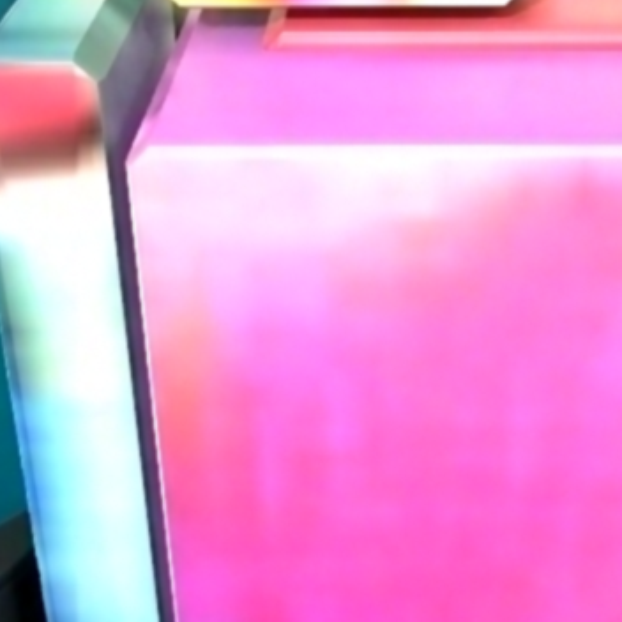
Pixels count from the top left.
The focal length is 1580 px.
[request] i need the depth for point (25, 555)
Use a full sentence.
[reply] From the viewpoint of this photo, point (25, 555) is 8.9 cm away.
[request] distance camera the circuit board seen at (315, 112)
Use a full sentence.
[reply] From the viewpoint of this photo, the circuit board seen at (315, 112) is 7.1 cm away.
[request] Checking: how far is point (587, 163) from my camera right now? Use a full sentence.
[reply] The distance from the camera to point (587, 163) comes out to 6.7 cm.
